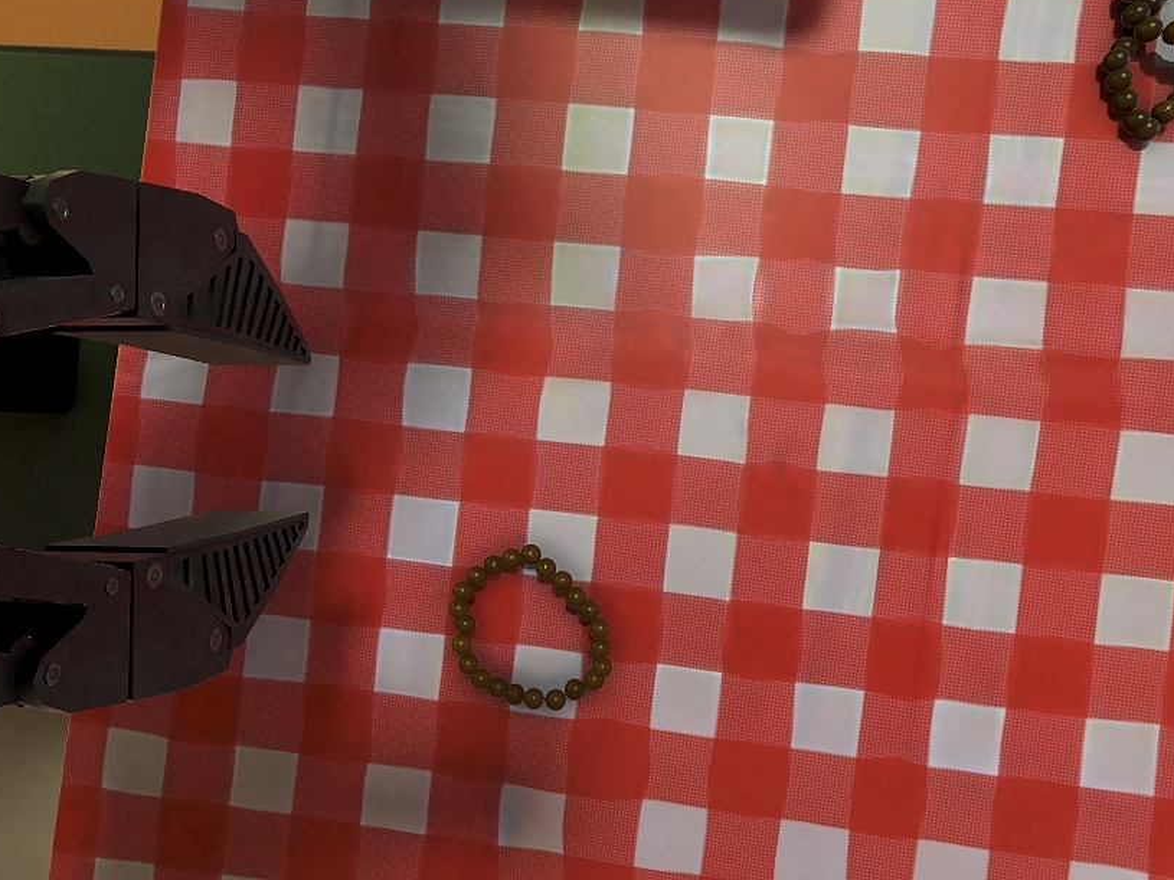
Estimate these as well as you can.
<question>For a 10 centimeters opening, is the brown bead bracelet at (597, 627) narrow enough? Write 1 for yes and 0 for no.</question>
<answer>1</answer>
